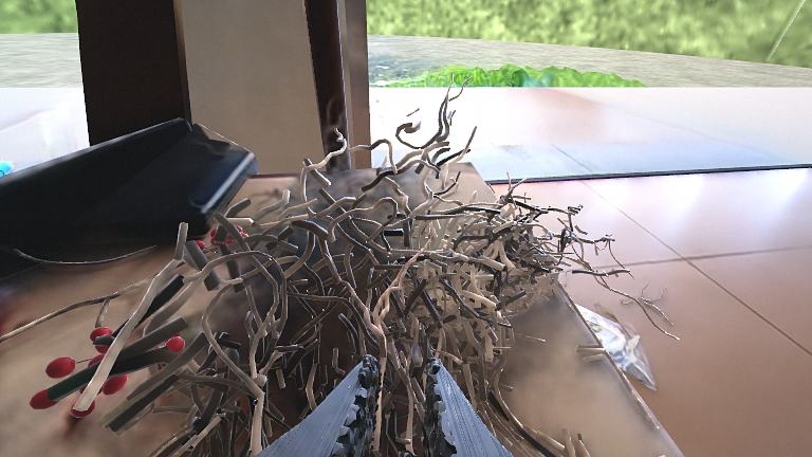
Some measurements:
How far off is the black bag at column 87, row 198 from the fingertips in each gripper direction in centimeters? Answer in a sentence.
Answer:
For the jaws to reach the black bag at column 87, row 198, they need to travel 29.8 cm left, 0.5 cm up and 19.7 cm forward.
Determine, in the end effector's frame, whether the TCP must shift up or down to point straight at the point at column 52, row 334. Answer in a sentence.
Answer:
In the end effector's frame, pointing straight at the point at column 52, row 334 requires the gripper to move down.
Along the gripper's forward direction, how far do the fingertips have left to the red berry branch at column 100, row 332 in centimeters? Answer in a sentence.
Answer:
The remaining forward travel before the fingers are even with the red berry branch at column 100, row 332 is 7.0 cm.
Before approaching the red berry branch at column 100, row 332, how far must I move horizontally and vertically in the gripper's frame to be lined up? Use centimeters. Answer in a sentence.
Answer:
The alignment correction needed for the red berry branch at column 100, row 332 in the end effector's frame is 17.3 cm left and 4.2 cm down.
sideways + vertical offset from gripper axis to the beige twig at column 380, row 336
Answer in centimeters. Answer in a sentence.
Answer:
The alignment correction needed for the beige twig at column 380, row 336 in the gripper frame is 1.3 cm left and 2.2 cm down.
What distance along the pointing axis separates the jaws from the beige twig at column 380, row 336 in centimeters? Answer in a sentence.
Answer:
In the pointing direction, the distance still to close between the jaws and the beige twig at column 380, row 336 is 4.7 cm.
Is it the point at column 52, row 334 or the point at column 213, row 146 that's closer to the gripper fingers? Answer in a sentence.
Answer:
Out of the point at column 52, row 334 and the point at column 213, row 146, the TCP is closer to the point at column 52, row 334.
